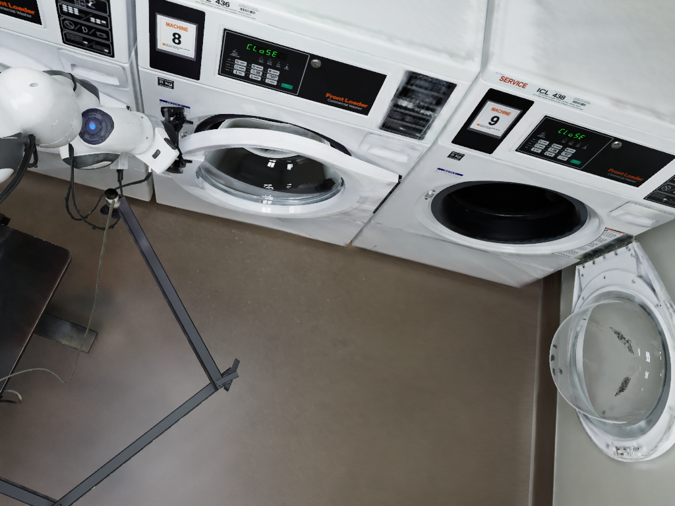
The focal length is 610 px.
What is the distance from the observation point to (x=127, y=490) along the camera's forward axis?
1880 millimetres

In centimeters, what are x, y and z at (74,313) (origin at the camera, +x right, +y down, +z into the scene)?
(-85.9, 19.7, 198.8)

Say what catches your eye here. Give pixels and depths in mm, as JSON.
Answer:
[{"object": "detergent dispenser drawer", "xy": [91, 71], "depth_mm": 1395}, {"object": "washer door", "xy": [596, 371], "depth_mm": 1686}]

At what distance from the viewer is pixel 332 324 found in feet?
7.148

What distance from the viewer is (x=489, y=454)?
217.8 cm

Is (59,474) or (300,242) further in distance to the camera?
(300,242)

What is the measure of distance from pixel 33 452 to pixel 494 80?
5.522 feet

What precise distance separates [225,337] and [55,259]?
0.850 metres

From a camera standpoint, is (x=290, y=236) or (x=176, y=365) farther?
(x=290, y=236)

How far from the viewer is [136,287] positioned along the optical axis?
2057mm

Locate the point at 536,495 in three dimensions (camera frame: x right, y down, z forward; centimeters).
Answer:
(70.1, 85.7, 215.0)

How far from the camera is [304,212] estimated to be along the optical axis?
183.7 cm

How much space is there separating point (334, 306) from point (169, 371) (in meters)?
0.609

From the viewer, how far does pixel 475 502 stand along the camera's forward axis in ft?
6.952

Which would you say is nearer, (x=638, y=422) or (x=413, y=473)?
(x=638, y=422)

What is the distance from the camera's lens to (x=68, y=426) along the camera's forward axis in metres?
1.892

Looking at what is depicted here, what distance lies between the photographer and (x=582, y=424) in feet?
6.167

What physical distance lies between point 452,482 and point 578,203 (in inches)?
42.32
